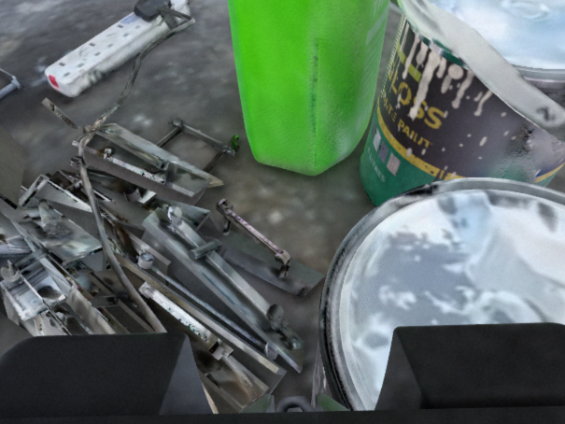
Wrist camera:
Prompt: For this image, determine the depth of the surface at <286, 78>. Give it in millimetres. Answer in JSON.
Response: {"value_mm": 380}

Prompt: How distant is the white power strip at pixel <106, 46> from the metal bracket at pixel <248, 359> (millimetres)? Answer in JSON.
Response: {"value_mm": 460}

Prompt: Tell me whether the white power strip at pixel <106, 46> is closer to the camera than the surface at <341, 350>. Answer in JSON.
Response: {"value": false}

Prompt: Tell me the distance between the surface at <58, 69> and the surface at <456, 221>. Give it in millimetres. Answer in JSON.
Response: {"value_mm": 528}

Prompt: distance from camera to the metal bracket at pixel <248, 359> (millimetres)? Answer in JSON.
Response: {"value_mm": 340}

Prompt: Report the depth value at the surface at <456, 221>. Give it in millimetres. Answer in JSON.
Response: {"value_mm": 235}

Prompt: Need depth of the surface at <329, 134> from the camera. Give it in millimetres. Answer in JSON.
Response: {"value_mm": 433}

Prompt: Does the surface at <474, 236> appear deeper in the image than the surface at <320, 107>? Answer in JSON.
Response: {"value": false}

